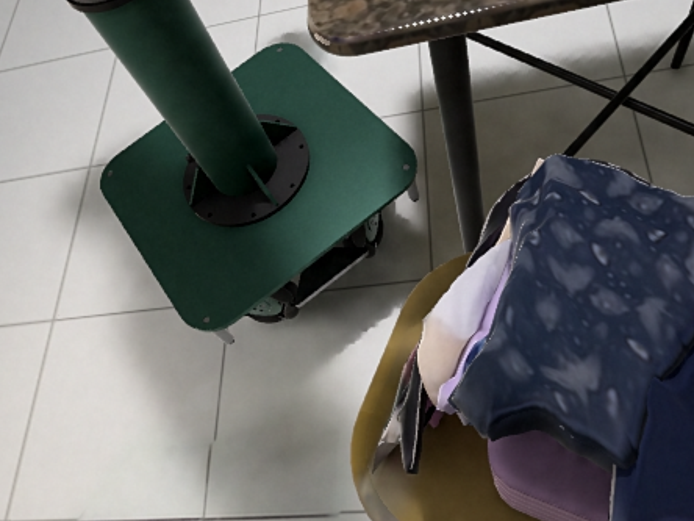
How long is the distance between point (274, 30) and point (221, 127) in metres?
0.851

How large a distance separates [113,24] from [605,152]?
0.957 metres

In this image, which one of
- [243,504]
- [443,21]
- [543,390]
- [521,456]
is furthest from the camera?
[243,504]

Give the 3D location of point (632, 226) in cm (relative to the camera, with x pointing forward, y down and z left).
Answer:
(38.6, -2.2, -18.3)

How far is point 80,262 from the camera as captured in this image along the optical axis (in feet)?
4.895

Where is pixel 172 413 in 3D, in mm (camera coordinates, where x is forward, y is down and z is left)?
(1228, 315, 357)

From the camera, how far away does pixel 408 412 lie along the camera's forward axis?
46.2cm

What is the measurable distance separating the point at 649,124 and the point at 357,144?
633 mm

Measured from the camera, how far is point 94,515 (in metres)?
1.164

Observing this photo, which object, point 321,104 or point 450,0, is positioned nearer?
point 450,0

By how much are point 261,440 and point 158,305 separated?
0.417m

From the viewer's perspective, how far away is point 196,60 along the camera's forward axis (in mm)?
879

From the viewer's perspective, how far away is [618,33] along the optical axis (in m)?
1.402

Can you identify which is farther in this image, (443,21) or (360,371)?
(360,371)

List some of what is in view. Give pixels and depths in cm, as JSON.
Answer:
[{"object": "navy patterned garment", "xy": [605, 279], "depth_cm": 37.0}]

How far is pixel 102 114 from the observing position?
1733 mm

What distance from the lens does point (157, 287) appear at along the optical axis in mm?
1395

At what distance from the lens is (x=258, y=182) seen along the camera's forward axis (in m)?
1.063
